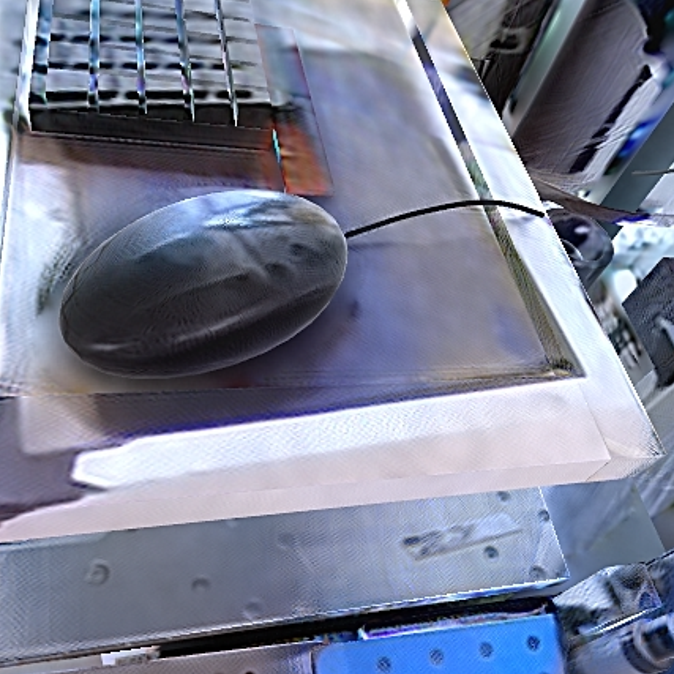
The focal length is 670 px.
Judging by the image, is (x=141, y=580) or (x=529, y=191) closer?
(x=529, y=191)

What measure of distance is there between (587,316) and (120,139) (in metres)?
0.21

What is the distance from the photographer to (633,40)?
1464 millimetres

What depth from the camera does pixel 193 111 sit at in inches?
11.23

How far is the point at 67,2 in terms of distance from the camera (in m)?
0.30

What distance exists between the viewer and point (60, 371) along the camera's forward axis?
0.718 feet

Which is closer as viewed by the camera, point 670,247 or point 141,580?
point 141,580

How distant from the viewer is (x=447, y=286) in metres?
0.28

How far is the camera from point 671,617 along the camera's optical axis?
35.0 centimetres

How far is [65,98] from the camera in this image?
268mm

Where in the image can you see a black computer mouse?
(187, 289)

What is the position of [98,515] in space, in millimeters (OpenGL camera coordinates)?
(-67, -50, -192)

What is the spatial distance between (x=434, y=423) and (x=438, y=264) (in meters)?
0.09

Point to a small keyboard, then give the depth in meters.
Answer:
(109,67), 0.282 meters

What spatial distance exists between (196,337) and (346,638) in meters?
0.39

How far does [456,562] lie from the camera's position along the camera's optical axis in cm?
51.3

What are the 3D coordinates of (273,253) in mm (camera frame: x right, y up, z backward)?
(-20, 28, -224)

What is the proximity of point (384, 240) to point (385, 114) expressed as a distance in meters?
0.09
